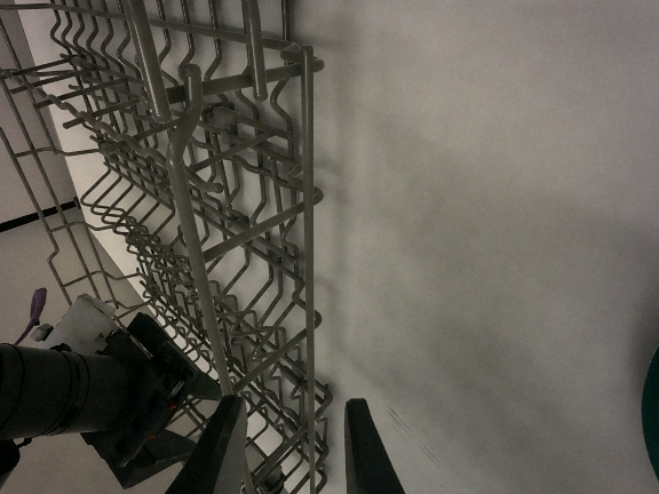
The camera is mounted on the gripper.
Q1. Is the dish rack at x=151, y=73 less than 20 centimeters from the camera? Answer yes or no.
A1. Yes

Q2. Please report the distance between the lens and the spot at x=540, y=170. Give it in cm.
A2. Roughly 13.0 centimeters

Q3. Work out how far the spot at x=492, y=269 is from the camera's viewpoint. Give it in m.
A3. Roughly 0.159 meters

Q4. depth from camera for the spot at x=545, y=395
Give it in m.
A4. Roughly 0.167 meters

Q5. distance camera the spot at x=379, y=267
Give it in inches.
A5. Roughly 8.1 inches

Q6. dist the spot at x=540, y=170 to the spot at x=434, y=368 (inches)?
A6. Roughly 4.9 inches

